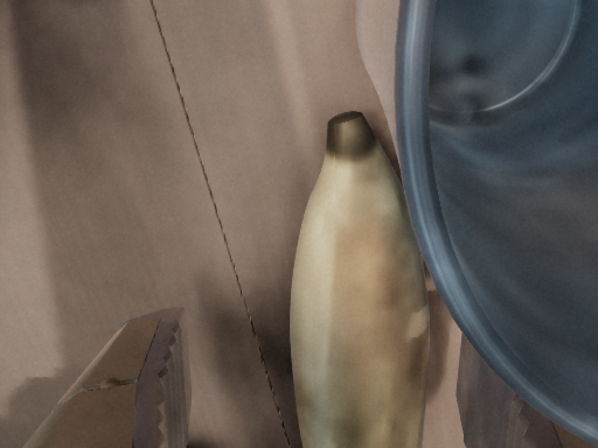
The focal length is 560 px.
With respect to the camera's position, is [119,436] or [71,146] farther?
[71,146]

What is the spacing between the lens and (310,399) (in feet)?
0.444

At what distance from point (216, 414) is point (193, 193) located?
0.233 feet

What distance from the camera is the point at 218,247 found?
0.486 ft

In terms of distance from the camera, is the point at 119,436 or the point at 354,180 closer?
the point at 119,436

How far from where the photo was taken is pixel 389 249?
12.1 cm

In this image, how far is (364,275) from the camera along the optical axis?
0.121 meters

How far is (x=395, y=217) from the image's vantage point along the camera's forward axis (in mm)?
122

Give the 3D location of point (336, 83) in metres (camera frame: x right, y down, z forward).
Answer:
(0.009, -0.034, 0.134)

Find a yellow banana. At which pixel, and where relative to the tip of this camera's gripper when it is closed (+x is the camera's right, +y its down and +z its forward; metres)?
(381, 352), offset (0.012, -0.002, -0.015)

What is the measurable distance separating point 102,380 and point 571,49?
0.121 metres

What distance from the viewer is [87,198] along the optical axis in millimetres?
141

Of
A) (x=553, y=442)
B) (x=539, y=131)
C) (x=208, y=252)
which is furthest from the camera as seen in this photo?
(x=208, y=252)

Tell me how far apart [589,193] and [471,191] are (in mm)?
22

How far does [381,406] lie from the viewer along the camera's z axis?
130mm

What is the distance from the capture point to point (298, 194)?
0.144 m

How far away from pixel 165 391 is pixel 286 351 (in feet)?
0.214

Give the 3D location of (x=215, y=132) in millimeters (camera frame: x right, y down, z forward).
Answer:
(-20, -22, 137)
